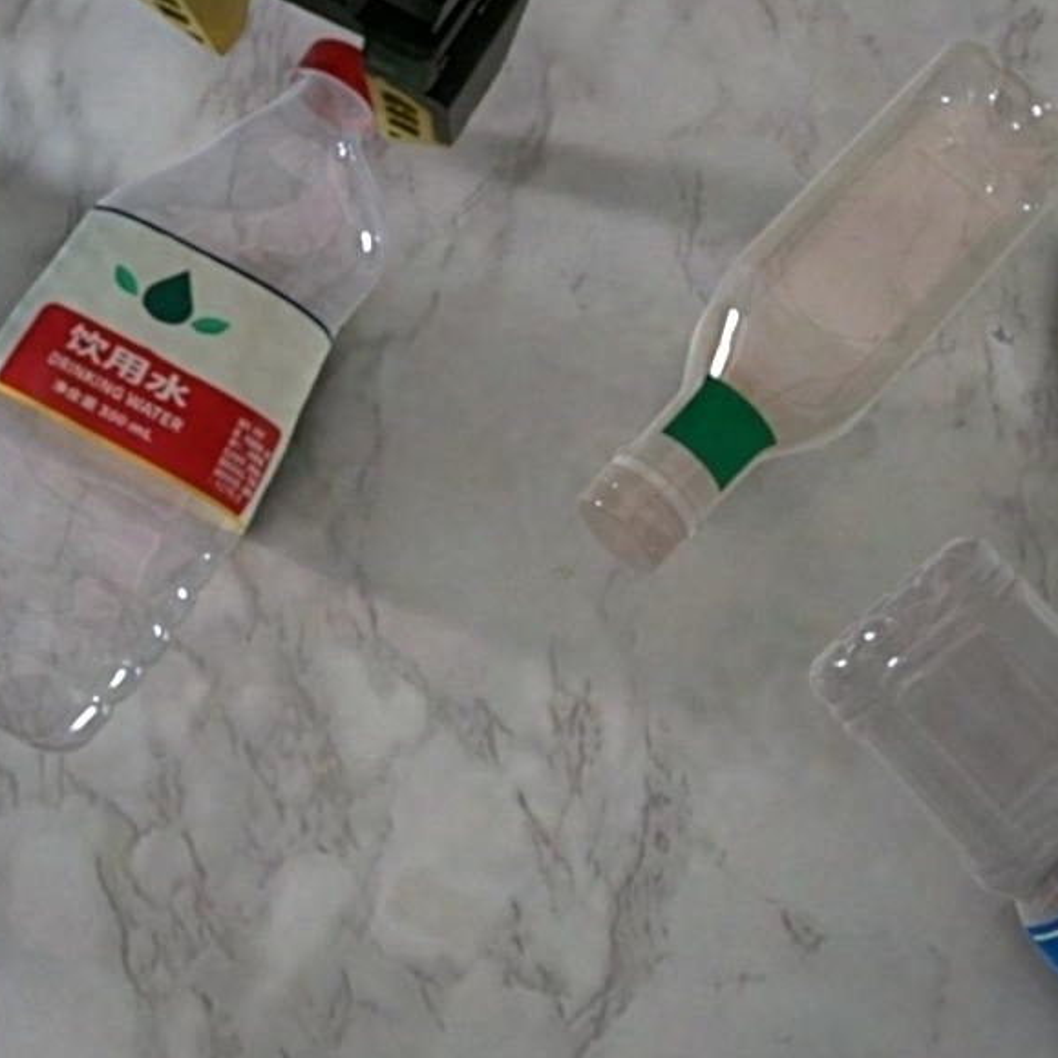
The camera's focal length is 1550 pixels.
What's the clear plastic bottle at (773,324)'s width (cm)?
5.5
distance camera the plastic bottle at (243,282)
[cm]
43.8
